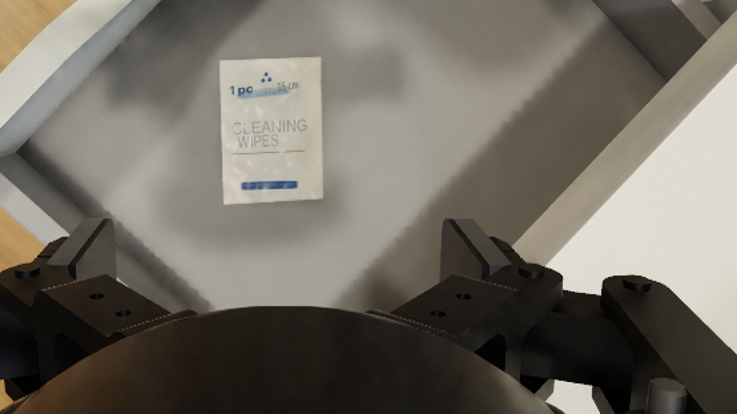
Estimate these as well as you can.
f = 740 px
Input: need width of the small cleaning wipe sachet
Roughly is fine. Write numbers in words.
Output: Six centimetres
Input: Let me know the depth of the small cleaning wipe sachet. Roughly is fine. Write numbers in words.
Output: Forty-two centimetres
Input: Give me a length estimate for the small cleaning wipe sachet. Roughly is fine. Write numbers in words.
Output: Eight centimetres
